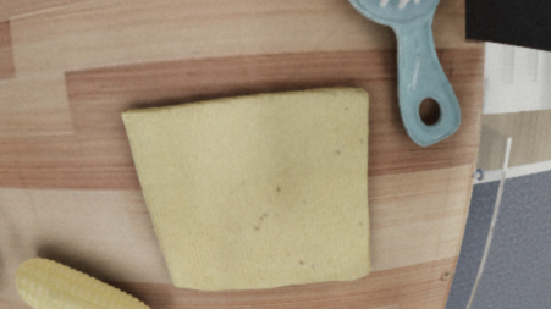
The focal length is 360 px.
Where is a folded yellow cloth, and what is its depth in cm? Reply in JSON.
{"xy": [288, 164], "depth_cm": 15.6}
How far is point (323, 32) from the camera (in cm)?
14.8
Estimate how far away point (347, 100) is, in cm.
14.8
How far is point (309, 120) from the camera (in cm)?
15.0
